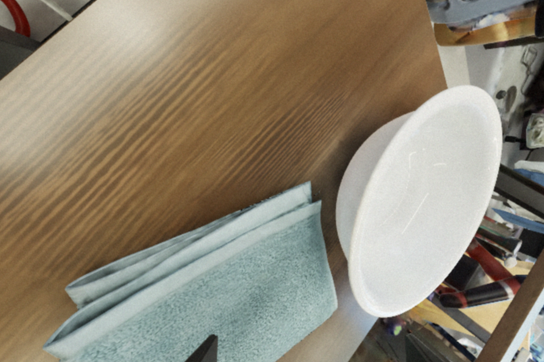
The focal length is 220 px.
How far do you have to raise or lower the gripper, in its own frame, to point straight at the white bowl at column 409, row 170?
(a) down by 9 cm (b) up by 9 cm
b
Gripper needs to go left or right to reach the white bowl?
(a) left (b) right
b
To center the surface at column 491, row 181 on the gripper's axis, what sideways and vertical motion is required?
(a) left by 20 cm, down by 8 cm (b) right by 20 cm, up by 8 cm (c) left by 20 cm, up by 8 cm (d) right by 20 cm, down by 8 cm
b
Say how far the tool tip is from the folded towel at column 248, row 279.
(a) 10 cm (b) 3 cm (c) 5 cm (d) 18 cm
a
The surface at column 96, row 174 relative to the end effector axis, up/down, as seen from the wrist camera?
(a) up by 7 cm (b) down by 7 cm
a
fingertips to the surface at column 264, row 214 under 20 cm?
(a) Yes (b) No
a
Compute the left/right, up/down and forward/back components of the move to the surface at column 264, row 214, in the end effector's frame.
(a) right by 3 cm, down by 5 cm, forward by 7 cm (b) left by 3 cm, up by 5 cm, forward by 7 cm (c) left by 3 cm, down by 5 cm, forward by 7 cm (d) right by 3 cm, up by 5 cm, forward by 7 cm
b
